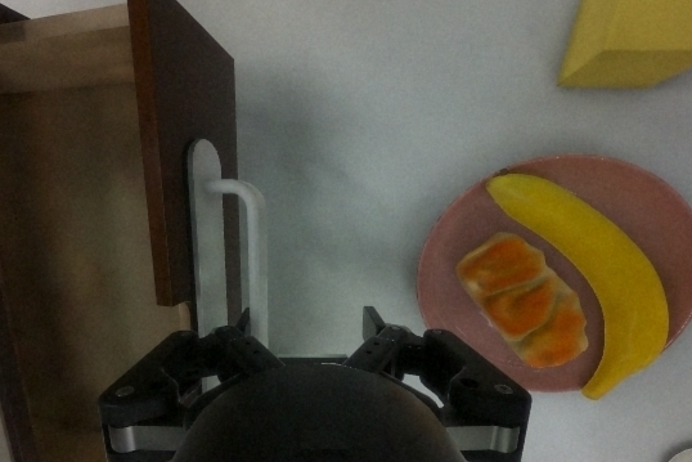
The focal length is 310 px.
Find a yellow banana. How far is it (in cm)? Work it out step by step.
Location: (612, 254)
Endpoints: (548, 180), (637, 371)
Span in the image = √((637 − 548)² + (371 − 180)²) = 211 px
Physical span ≈ 16.0 cm
Distance = focal length × physical span ÷ span in the image = 310 × 16.0 ÷ 211 = 23.5 cm
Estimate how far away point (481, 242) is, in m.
0.279
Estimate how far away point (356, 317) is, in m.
0.331
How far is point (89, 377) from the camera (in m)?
0.290
